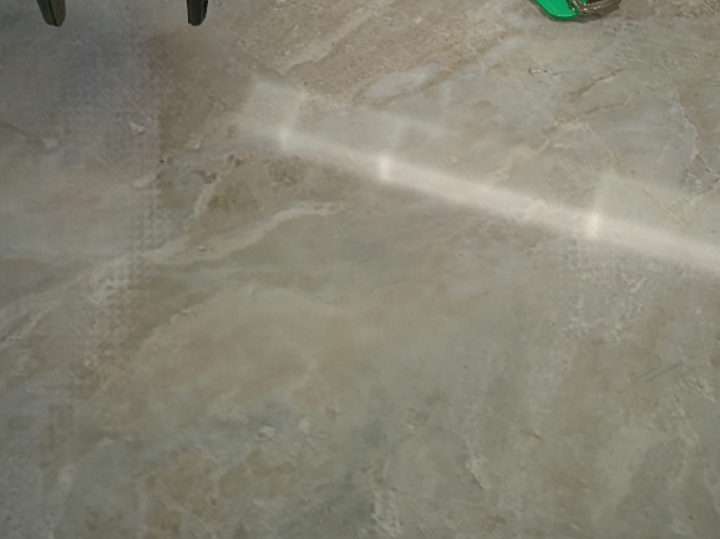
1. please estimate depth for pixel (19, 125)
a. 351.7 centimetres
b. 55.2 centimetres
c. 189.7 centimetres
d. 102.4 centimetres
b
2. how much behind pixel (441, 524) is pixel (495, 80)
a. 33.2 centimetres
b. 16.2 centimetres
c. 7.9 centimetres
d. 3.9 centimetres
c
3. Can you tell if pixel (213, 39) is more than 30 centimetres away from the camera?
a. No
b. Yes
b
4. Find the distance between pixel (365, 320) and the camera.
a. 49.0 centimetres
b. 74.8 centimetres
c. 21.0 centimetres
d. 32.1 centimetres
a
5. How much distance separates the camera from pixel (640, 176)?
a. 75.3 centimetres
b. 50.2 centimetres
b
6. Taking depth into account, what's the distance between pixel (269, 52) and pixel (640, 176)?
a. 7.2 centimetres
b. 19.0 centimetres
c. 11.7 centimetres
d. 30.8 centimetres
b
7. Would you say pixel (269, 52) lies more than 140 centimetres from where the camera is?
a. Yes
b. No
b
